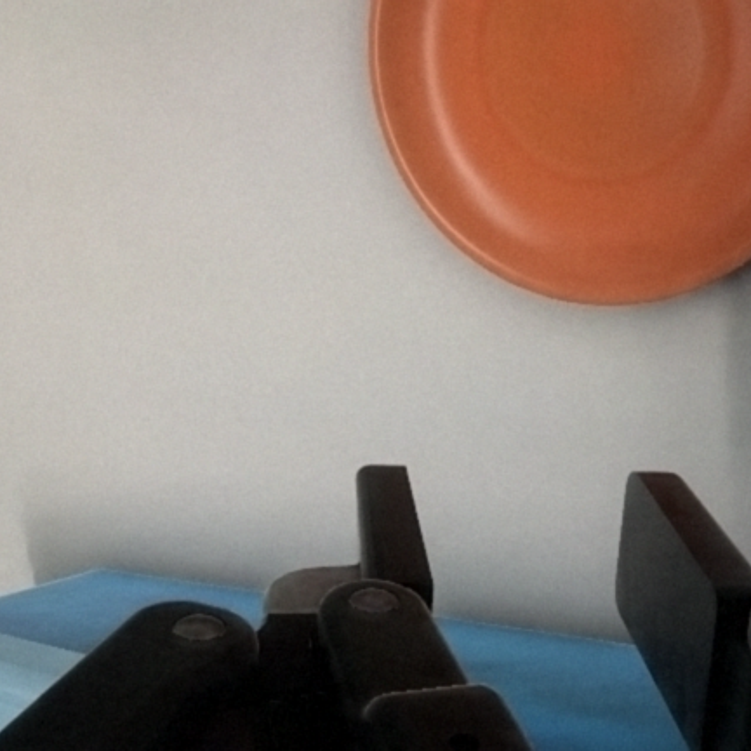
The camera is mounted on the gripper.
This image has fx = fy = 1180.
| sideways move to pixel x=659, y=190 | 0.041 meters right |
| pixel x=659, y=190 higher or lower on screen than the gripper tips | higher |
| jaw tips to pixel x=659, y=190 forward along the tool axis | 0.080 meters |
